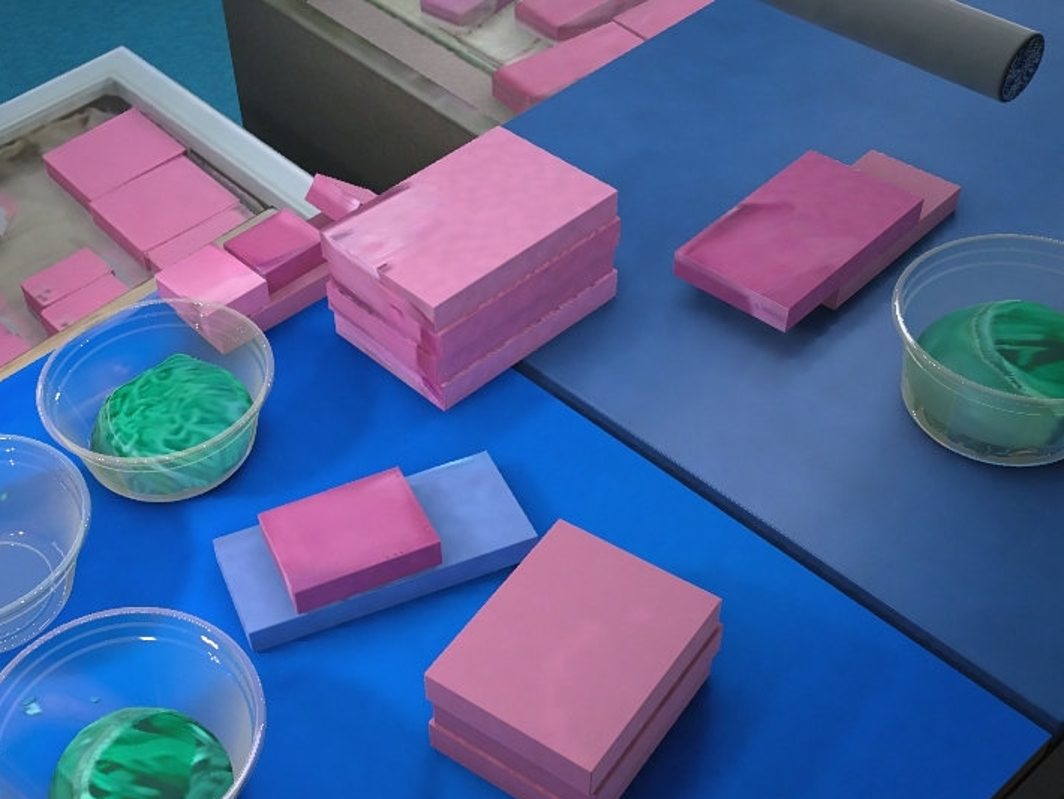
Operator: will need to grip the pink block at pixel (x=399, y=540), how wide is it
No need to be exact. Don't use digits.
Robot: Eight centimetres
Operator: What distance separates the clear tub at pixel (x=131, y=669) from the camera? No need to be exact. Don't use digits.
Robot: Seventy centimetres
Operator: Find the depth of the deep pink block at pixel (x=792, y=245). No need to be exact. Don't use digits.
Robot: Eighty-eight centimetres
